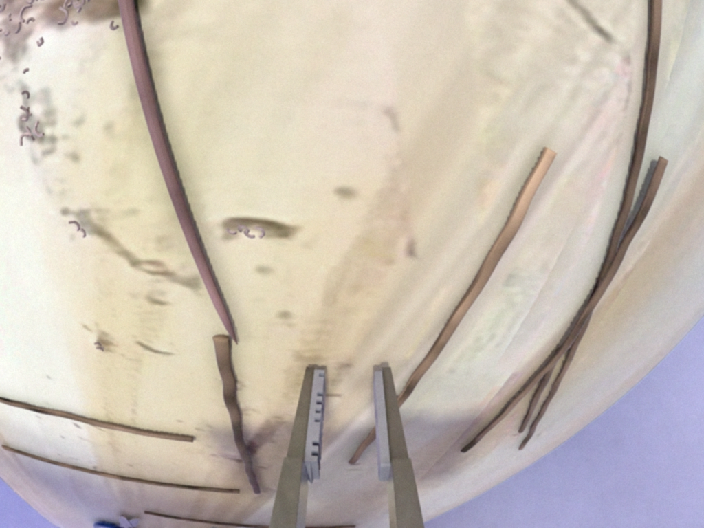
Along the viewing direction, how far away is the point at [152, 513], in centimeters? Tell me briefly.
Maybe 27.4 cm.

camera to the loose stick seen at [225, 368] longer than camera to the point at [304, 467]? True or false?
true

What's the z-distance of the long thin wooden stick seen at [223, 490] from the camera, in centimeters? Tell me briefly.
Roughly 22.7 cm.

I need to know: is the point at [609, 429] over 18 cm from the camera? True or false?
true

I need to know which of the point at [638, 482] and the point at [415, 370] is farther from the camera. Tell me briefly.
Farther: the point at [638, 482]

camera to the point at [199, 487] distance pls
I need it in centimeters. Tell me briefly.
Its depth is about 22.3 cm.

